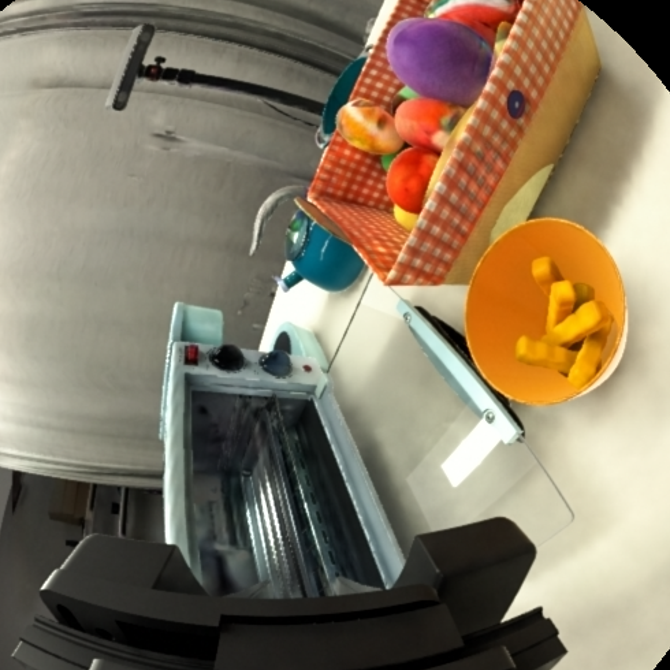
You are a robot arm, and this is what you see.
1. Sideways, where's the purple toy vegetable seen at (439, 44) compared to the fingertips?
right by 8.2 cm
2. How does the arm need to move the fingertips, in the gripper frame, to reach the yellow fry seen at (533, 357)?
right by 11.4 cm, up by 10.9 cm, forward by 1.9 cm
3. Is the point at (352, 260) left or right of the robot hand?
right
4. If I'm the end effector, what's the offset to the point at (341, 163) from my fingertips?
right by 4.2 cm, up by 26.9 cm, forward by 19.2 cm
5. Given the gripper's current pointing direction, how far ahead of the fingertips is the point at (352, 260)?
26.3 cm
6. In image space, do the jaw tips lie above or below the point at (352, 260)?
below
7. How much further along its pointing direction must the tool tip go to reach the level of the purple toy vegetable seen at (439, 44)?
3.7 cm
